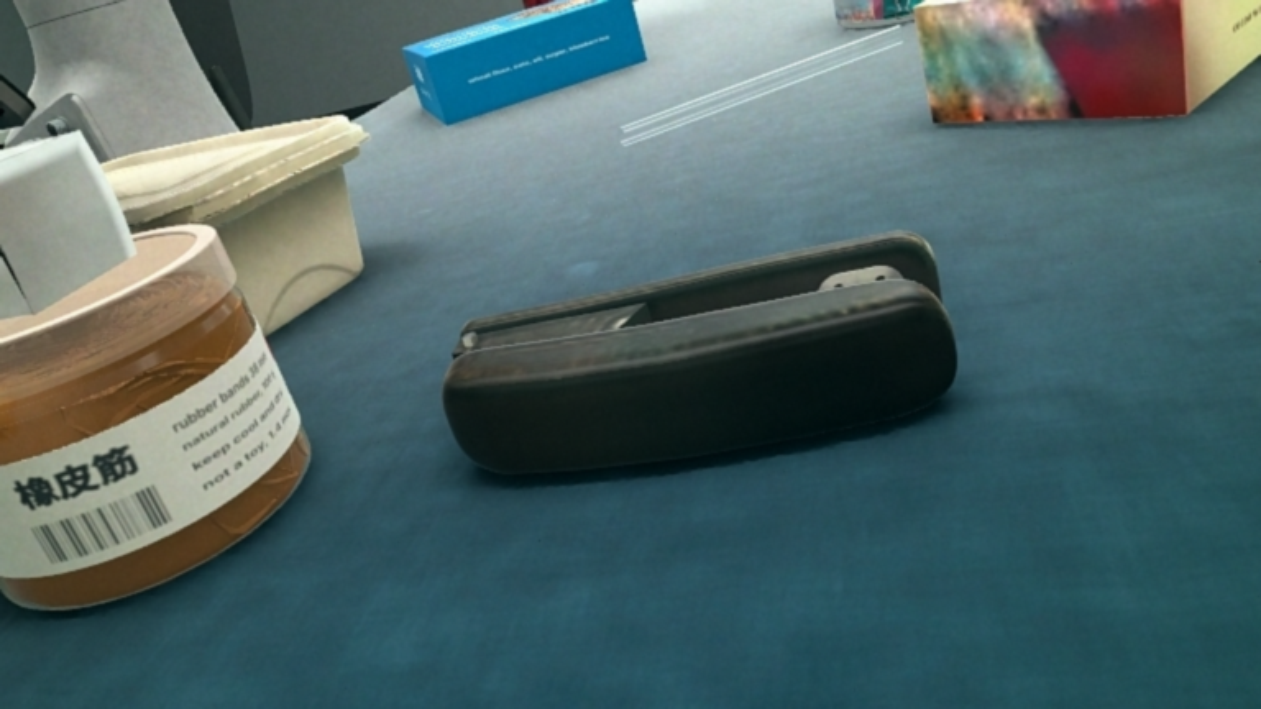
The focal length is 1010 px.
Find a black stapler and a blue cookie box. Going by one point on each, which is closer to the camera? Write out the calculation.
Black stapler: at (856, 306), depth ≈ 21.2 cm
Blue cookie box: at (541, 56), depth ≈ 73.7 cm
Depths: 21.2 < 73.7
Closer to the camera: black stapler
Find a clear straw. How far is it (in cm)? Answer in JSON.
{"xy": [641, 133], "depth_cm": 52.3}
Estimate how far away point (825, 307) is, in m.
0.215
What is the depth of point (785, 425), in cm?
21.9
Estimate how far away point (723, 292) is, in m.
0.248
